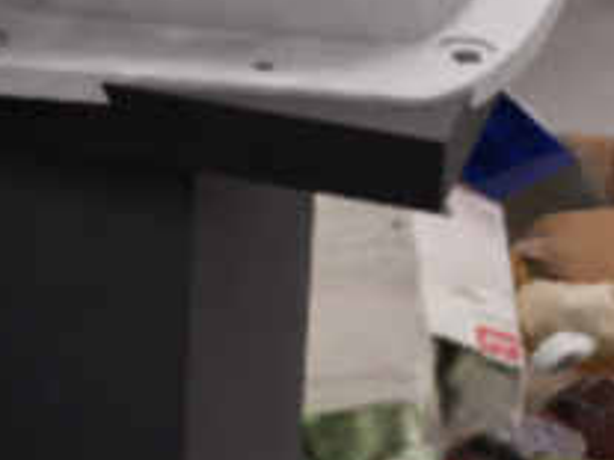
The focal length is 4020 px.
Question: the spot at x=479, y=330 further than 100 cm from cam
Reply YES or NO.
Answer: YES

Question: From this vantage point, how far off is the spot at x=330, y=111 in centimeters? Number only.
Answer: 107.2

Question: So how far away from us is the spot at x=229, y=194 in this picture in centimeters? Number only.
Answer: 114.9

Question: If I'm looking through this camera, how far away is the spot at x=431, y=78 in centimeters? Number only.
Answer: 108.4

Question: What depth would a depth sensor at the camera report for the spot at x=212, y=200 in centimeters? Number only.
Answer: 112.9

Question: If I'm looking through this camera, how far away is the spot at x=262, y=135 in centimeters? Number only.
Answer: 107.4

